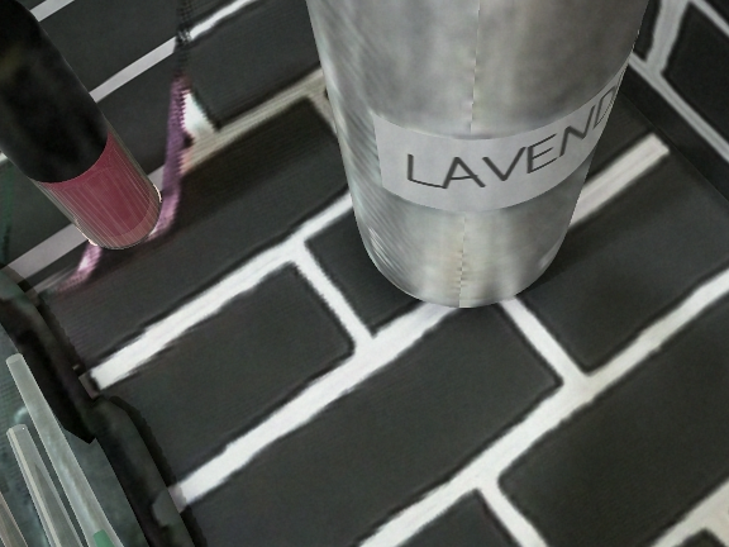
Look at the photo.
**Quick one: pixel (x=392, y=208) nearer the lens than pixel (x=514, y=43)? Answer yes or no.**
no

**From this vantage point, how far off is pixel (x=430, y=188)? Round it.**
0.18 m

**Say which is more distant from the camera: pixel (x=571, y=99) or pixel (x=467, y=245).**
pixel (x=467, y=245)

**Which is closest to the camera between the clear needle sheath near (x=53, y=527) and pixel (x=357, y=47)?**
pixel (x=357, y=47)

